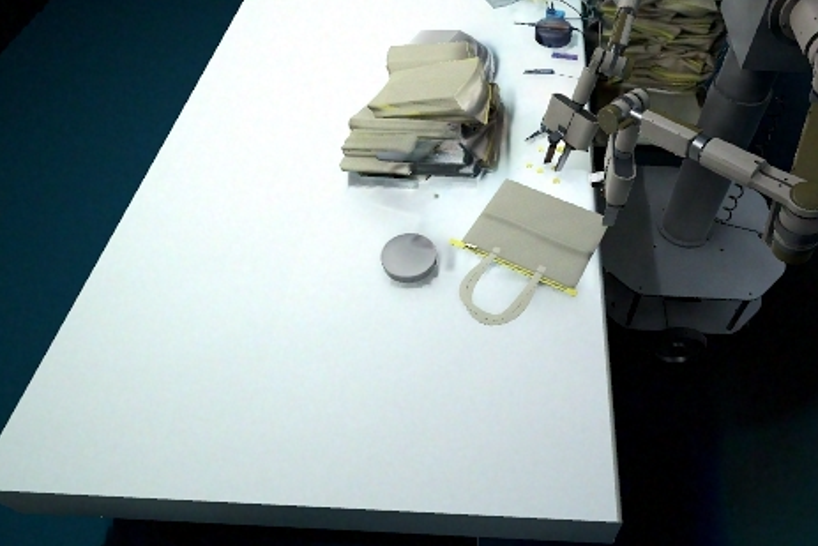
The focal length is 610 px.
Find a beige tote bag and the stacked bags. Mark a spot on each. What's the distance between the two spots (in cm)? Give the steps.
Beige tote bag: at (553, 227), depth ≈ 151.7 cm
Stacked bags: at (366, 119), depth ≈ 158.2 cm
Gap across the image ≈ 55.8 cm
Depth gap = 158.2 - 151.7 = 6.5 cm
Total distance = √(gap across the image² + depth gap²) = √(55.8² + 6.5²) = 56.2 cm
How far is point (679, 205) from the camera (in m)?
1.92
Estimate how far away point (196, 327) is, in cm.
131.8
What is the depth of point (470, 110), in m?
1.56
